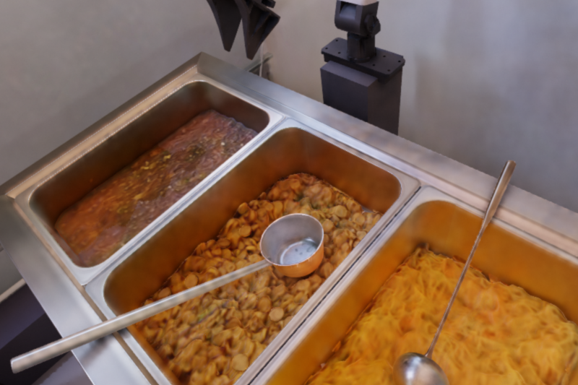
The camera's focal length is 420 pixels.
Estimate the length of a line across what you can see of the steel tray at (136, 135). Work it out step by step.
Physical size ≈ 53.2 cm
Opposite edges: (48, 243), (232, 88)
Apparent size = √((232 − 48)² + (243 − 88)²) = 241 px
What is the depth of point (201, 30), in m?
1.463
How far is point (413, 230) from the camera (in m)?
0.758
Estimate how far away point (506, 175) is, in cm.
68.1
